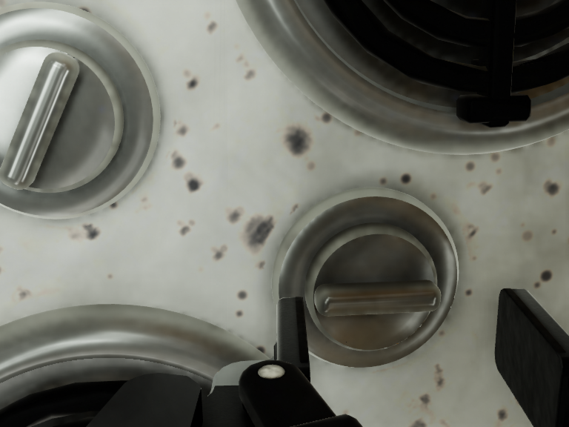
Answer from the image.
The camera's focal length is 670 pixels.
Q: What lateral offset separates the stove knob @ (373, 270) from the gripper's fingertips?
A: Left 0.2 in.
Q: Tell me how the hand must move, in its own frame, to be at the point at (209, 94).
A: Left 1.9 in, then up 2.2 in, then forward 0.6 in.
Q: From the wrist camera, does the point at (182, 262) show up left or right of the gripper?
A: Left.
Q: Operator check: the point at (478, 422) left or right of TCP?
A: Right.
